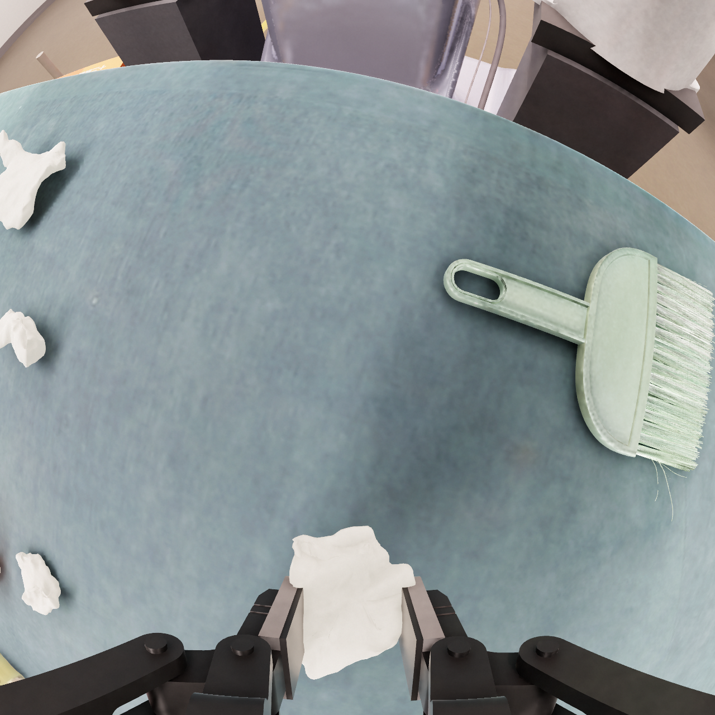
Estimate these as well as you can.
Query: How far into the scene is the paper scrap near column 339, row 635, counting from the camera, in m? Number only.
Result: 0.087
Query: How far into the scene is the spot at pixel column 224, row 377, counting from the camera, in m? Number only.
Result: 0.164
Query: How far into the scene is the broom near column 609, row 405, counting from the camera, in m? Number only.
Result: 0.153
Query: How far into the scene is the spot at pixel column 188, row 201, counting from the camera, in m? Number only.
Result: 0.175
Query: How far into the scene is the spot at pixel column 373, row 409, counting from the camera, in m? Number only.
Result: 0.162
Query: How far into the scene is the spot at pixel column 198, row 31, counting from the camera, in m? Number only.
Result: 0.267
